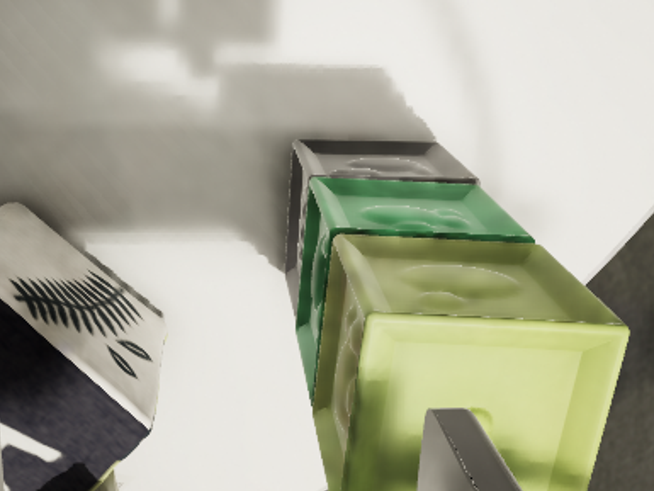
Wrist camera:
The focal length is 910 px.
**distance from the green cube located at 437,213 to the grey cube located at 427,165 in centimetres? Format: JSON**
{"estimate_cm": 6}

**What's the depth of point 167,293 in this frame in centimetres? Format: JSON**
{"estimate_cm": 35}

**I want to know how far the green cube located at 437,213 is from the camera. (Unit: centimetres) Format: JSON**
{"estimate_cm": 27}

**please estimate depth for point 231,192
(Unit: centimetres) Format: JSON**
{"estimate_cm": 34}

